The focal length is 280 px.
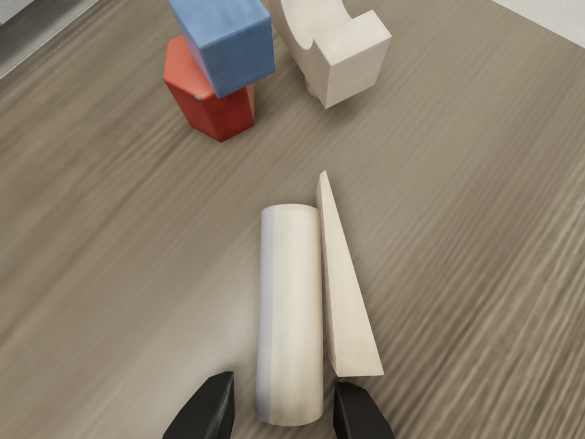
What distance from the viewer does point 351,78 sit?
12.6 cm

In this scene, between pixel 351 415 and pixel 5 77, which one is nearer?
pixel 351 415

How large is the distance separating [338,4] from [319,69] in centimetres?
3.9

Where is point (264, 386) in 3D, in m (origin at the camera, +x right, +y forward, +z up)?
(-0.011, 0.112, -0.068)

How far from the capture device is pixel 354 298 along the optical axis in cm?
11.8

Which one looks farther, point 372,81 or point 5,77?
point 5,77

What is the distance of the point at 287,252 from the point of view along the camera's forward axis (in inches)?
4.77

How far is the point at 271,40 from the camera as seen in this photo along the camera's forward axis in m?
0.114

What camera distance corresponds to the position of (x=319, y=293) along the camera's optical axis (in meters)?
0.125

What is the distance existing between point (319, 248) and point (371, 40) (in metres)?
0.090

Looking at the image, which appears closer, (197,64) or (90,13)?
(197,64)

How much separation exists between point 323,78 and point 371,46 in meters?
0.023

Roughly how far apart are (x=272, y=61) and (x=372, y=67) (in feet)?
0.148

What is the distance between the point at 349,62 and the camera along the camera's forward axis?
114 millimetres

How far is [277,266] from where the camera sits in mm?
121

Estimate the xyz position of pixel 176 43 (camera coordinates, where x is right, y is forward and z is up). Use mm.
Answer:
(-56, 135, 86)

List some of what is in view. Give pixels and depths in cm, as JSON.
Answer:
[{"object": "blue cube", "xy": [223, 30], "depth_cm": 10.2}, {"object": "wooden triangular wedge", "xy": [341, 279], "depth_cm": 11.9}, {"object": "wooden arch", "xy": [340, 47], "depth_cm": 11.2}]

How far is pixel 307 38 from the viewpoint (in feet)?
0.428
